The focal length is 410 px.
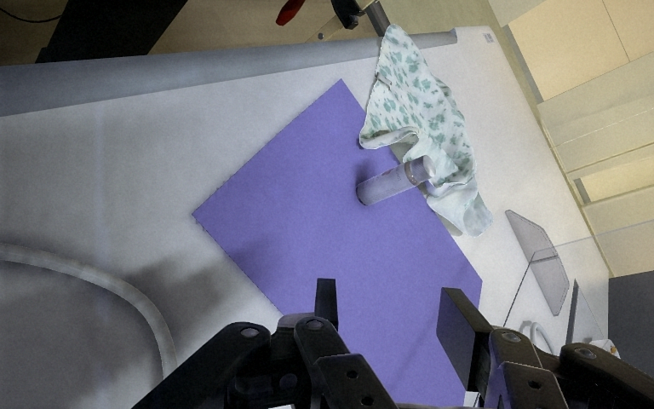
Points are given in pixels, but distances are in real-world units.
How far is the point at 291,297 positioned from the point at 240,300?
0.139 ft

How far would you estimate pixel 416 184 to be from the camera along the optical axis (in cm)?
36.2

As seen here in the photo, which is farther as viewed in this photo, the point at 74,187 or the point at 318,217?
the point at 318,217

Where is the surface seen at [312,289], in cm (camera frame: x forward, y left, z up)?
(31.5, 1.2, -6.6)

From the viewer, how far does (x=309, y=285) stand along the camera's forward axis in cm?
31.4

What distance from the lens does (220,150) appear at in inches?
11.78

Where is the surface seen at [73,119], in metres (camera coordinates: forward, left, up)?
(0.231, 0.145, 0.048)

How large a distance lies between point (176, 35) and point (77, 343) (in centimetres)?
125.0

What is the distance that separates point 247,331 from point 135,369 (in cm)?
13.8

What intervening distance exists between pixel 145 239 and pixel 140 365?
0.069 m

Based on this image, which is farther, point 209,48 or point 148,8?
point 209,48

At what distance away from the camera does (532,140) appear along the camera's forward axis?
3.310 ft

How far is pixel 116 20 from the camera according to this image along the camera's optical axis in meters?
0.420

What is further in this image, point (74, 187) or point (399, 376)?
point (399, 376)

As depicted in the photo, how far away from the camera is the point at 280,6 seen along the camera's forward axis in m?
1.697

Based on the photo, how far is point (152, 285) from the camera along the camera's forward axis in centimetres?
23.2

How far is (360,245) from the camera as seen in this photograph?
1.234 feet
